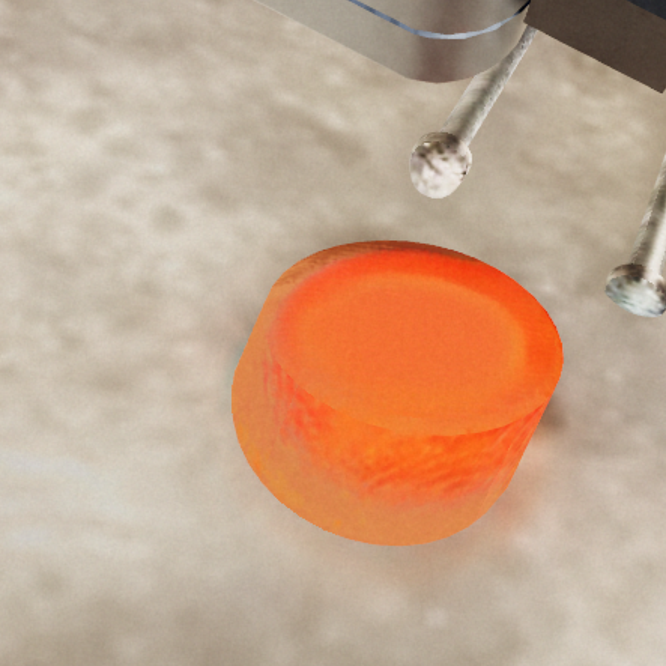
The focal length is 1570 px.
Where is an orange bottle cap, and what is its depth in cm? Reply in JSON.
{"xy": [351, 411], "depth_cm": 18.0}
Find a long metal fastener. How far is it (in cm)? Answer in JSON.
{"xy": [436, 155], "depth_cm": 22.8}
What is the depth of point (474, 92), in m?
0.24
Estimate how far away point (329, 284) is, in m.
0.20
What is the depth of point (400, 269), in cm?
20.2
